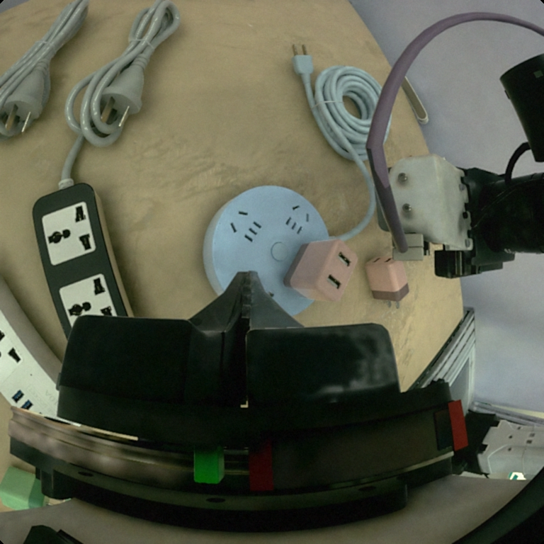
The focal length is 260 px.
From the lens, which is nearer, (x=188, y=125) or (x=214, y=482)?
(x=214, y=482)

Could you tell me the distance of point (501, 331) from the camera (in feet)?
1.377

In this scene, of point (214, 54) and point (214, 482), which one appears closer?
point (214, 482)

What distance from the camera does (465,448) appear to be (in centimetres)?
21.7

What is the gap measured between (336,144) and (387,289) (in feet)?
0.554

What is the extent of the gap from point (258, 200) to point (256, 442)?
18.9 centimetres

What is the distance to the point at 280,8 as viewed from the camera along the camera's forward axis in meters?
0.240

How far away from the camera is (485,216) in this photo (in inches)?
5.67

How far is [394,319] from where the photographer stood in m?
0.324

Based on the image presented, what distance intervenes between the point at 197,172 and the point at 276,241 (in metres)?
0.088

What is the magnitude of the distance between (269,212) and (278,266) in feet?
0.143

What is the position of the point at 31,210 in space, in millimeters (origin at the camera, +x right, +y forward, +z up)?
(-186, 140, 48)

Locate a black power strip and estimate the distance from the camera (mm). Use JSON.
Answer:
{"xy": [77, 241], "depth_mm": 137}

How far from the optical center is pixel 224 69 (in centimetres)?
21.0

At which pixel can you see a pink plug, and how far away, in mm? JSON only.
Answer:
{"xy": [320, 272], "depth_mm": 171}

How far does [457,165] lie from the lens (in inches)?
15.22

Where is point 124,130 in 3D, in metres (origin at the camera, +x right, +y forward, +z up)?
(-0.122, 0.173, 0.117)

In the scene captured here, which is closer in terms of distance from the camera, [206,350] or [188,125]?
[206,350]

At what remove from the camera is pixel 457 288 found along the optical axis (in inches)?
16.84
